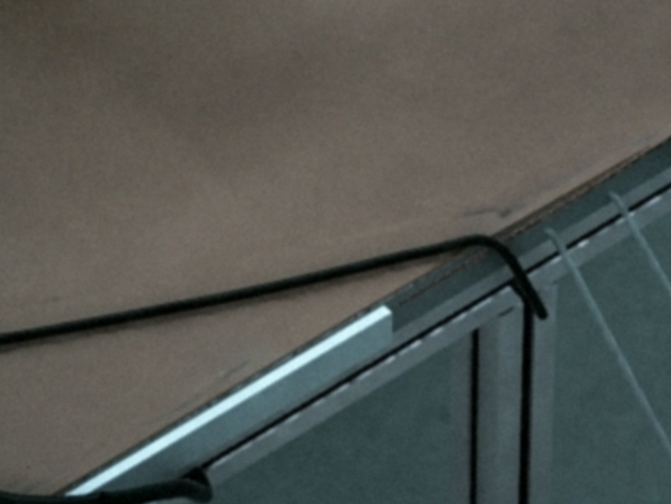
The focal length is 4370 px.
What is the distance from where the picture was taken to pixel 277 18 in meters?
2.271

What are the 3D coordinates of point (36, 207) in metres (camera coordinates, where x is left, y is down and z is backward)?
(0.149, -0.022, -2.181)

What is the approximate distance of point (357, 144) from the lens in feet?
7.244

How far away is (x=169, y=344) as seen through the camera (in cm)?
211.8

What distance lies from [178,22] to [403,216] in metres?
0.181

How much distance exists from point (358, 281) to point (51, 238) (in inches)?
6.11

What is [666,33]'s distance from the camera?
2260mm

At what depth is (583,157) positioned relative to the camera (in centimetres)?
220.0

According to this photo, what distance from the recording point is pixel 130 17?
2.273 meters

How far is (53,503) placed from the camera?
2039mm

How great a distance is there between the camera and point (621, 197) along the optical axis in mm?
2230

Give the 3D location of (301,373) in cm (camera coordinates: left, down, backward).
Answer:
(1.6, 5.9, -211.5)

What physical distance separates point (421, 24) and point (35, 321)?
28.0 cm

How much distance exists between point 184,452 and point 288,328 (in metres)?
0.084

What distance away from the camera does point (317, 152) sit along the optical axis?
220.5 cm

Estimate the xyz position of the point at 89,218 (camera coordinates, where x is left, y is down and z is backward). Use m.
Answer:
(0.122, -0.017, -2.176)

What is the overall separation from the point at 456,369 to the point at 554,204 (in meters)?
0.145

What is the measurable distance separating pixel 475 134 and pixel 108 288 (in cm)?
20.9
